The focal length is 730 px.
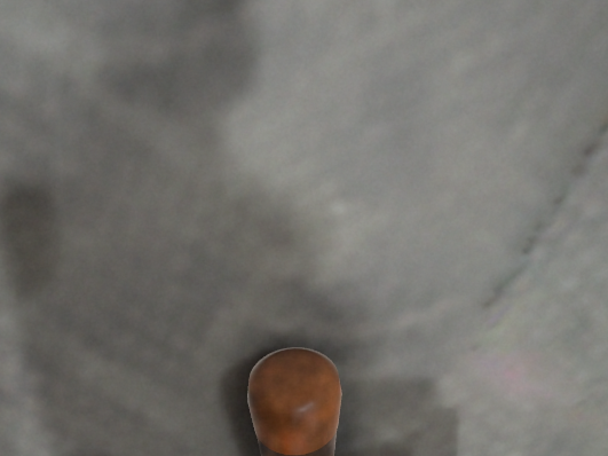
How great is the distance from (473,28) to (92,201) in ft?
0.174

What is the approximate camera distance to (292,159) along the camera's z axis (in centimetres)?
9.3

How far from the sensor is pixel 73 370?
11.3 centimetres

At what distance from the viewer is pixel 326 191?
0.096 m

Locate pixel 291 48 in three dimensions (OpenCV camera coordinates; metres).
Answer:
(-0.001, -0.021, 0.086)

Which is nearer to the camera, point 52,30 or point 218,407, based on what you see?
point 52,30

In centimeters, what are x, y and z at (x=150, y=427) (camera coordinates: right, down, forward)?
(-2.5, 3.2, 11.9)

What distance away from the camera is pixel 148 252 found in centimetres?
10.1

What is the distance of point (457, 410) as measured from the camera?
11.6 centimetres

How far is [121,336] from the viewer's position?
0.358 ft

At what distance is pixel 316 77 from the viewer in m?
0.088

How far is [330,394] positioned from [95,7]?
5.8 cm

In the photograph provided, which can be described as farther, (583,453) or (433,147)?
(583,453)

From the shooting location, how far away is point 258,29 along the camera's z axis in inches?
3.34

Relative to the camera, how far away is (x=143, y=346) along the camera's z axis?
0.361 feet

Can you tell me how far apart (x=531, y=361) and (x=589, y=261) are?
0.019 metres

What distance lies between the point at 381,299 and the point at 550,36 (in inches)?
1.66

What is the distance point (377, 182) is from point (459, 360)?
0.109 feet

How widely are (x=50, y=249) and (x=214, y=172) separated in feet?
0.085

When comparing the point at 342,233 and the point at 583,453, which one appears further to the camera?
the point at 583,453

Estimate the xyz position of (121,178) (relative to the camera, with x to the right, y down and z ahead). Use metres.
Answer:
(-0.023, -0.006, 0.095)
